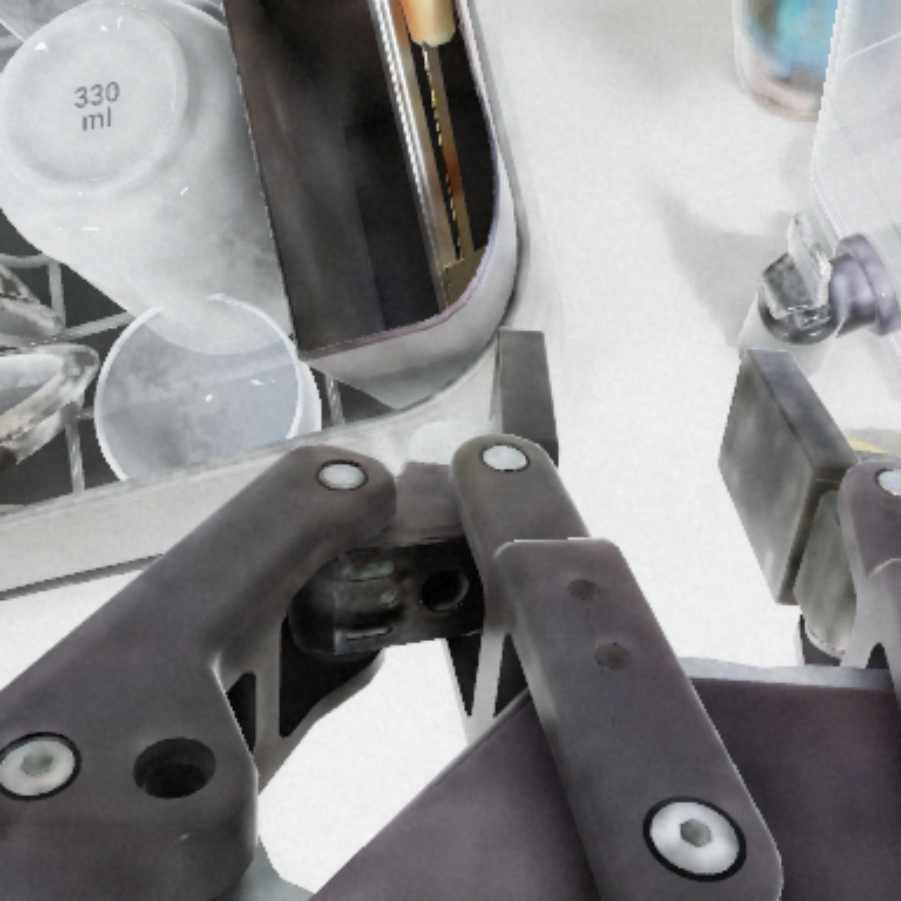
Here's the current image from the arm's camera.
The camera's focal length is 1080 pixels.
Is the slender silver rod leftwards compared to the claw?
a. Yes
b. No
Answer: a. Yes
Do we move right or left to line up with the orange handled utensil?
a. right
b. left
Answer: b. left
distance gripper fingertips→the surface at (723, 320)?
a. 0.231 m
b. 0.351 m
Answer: a. 0.231 m
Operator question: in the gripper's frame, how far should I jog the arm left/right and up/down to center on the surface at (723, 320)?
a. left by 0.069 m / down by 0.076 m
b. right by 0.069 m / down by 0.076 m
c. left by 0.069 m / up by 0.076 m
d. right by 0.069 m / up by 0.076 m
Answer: b. right by 0.069 m / down by 0.076 m
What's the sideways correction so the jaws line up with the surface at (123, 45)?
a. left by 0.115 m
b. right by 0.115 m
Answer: a. left by 0.115 m
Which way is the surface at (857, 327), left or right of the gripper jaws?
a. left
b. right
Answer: b. right
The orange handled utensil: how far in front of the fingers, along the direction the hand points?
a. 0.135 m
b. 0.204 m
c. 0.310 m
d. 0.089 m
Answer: a. 0.135 m
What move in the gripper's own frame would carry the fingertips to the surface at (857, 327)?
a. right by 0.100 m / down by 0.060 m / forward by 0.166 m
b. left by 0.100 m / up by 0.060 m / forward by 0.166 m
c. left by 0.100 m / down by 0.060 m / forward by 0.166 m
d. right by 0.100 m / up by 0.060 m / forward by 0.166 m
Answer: a. right by 0.100 m / down by 0.060 m / forward by 0.166 m
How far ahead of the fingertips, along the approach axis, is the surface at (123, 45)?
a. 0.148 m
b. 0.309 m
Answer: a. 0.148 m
